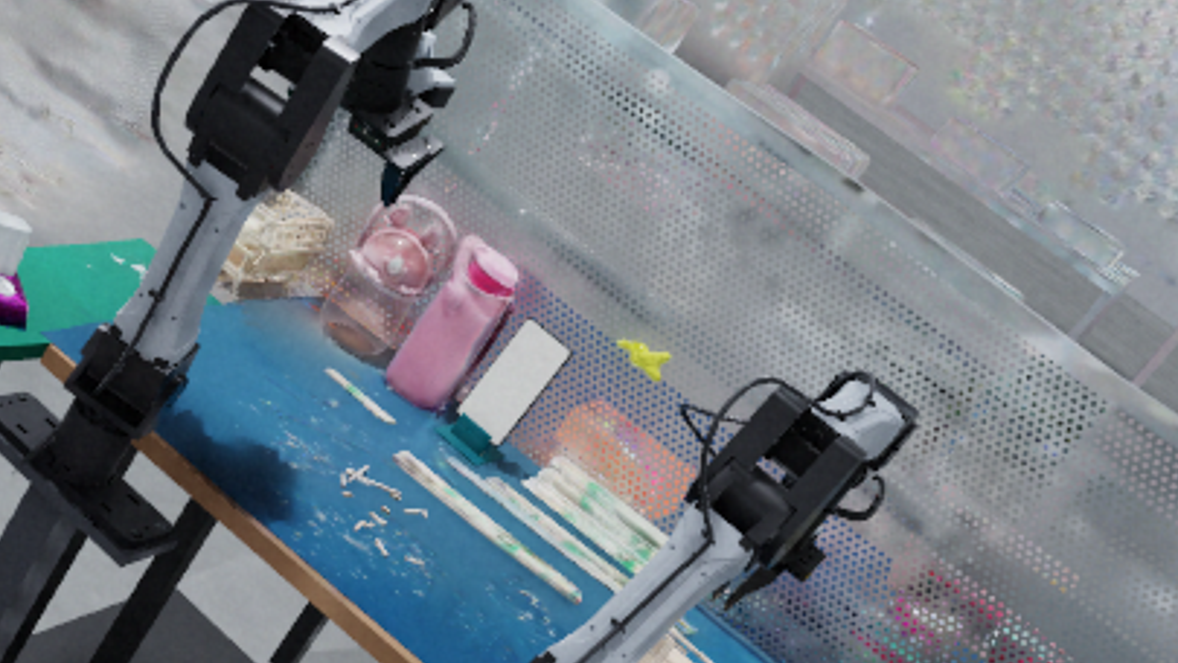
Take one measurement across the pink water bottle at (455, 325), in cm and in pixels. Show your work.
Physical size ≈ 9.2 cm
Edges: (424, 309), (490, 345)
Size in pixels = sqrt((490 - 424)^2 + (345 - 309)^2) = 75 px
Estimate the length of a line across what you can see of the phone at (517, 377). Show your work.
Physical size ≈ 14.2 cm
Edges: (480, 426), (552, 333)
Size in pixels = sqrt((552 - 480)^2 + (426 - 333)^2) = 118 px
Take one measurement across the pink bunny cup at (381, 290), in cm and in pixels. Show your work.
Physical size ≈ 21.2 cm
Edges: (349, 351), (430, 201)
Size in pixels = sqrt((430 - 349)^2 + (351 - 201)^2) = 170 px
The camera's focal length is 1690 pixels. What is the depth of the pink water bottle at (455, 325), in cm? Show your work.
Depth = focal length * physical size / size in pixels = 1690 * 9.2 / 75 = 207.3 cm
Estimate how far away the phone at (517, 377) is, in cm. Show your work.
Depth = focal length * physical size / size in pixels = 1690 * 14.2 / 118 = 203.4 cm
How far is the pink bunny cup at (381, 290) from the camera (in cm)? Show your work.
Depth = focal length * physical size / size in pixels = 1690 * 21.2 / 170 = 210.8 cm
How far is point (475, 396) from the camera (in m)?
2.055
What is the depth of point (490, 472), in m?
2.041
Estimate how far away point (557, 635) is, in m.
1.787
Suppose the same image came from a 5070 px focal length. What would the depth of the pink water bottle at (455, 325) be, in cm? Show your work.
Depth = focal length * physical size / size in pixels = 5070 * 9.2 / 75 = 621.9 cm
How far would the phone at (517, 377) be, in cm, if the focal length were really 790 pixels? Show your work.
Depth = focal length * physical size / size in pixels = 790 * 14.2 / 118 = 95.1 cm
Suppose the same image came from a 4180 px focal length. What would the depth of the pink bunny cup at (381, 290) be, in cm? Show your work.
Depth = focal length * physical size / size in pixels = 4180 * 21.2 / 170 = 521.3 cm
